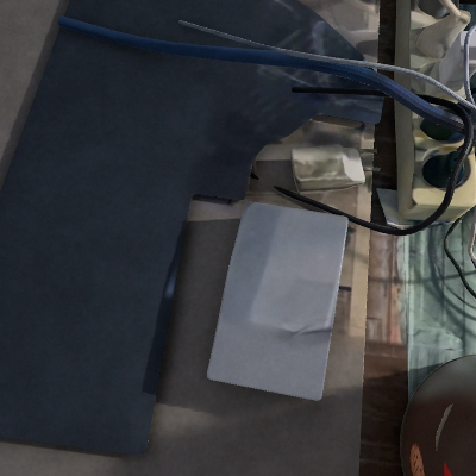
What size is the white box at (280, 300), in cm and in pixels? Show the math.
Physical size ≈ 13.5 cm
Edges: (263, 390), (299, 209)
Size in pixels = √((299 - 263)² + (390 - 209)²) = 185 px
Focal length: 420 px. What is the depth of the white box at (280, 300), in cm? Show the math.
Depth = focal length × physical size / size in pixels = 420 × 13.5 / 185 = 30.6 cm
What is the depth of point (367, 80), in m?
0.305
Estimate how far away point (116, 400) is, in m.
0.317
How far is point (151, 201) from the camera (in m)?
0.363
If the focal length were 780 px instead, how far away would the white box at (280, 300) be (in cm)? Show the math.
Depth = focal length × physical size / size in pixels = 780 × 13.5 / 185 = 56.9 cm
